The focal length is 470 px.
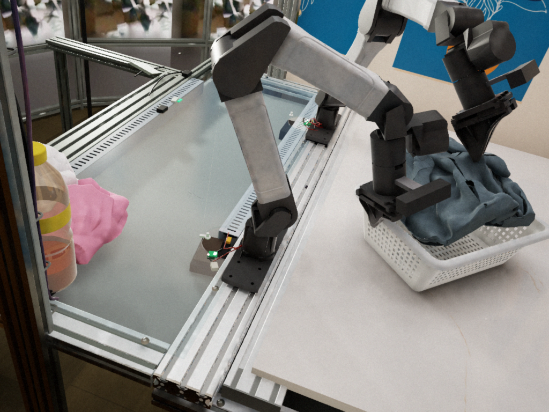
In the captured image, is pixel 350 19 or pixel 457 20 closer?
pixel 457 20

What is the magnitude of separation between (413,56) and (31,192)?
1285mm

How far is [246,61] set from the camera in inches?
24.71

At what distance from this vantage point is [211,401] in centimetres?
65.5

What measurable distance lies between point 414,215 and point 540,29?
847mm

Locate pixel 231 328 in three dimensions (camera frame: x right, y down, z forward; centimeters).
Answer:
(-6.8, 19.4, 75.3)

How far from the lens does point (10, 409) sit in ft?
4.485

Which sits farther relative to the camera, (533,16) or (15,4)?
(533,16)

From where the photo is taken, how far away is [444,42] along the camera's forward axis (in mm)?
848

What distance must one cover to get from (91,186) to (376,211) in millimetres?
522

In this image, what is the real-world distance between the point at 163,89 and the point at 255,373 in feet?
3.270

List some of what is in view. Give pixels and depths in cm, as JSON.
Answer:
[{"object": "cable", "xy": [28, 125], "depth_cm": 51.7}]

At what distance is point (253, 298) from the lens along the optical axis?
0.810m

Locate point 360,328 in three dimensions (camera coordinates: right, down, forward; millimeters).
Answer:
(144, 205, 797)

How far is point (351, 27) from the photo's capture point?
152.6 centimetres

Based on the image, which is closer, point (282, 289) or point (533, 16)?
point (282, 289)

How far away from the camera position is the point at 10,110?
0.490m

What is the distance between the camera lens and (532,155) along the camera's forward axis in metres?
1.480
